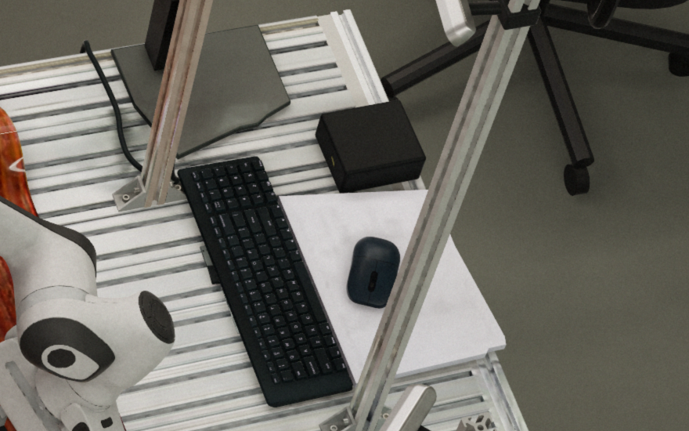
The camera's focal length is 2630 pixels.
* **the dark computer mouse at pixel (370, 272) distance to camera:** 345 centimetres
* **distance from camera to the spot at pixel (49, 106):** 356 centimetres
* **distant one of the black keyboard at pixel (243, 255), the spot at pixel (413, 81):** the spot at pixel (413, 81)
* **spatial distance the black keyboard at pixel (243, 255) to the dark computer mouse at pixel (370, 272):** 17 centimetres
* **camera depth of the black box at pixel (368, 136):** 357 centimetres
